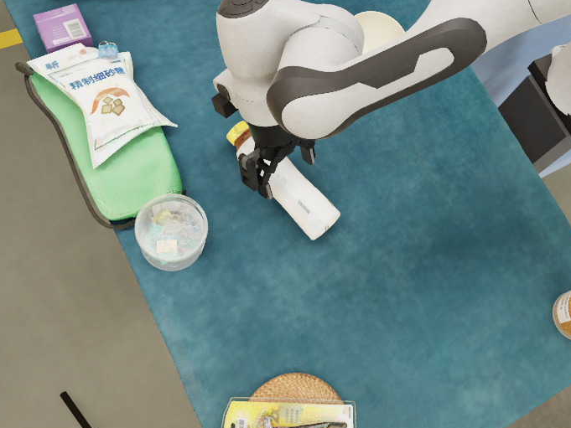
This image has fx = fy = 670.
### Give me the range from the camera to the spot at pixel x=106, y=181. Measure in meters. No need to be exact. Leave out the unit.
1.05

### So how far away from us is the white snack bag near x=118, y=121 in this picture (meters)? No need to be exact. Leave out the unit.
1.05

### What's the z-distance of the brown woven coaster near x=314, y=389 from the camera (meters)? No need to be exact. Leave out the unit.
1.00

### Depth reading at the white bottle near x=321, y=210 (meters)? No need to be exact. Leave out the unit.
1.04

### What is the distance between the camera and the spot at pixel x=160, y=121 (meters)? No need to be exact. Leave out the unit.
1.09

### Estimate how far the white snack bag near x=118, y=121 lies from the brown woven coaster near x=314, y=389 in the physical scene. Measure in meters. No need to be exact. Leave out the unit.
0.51

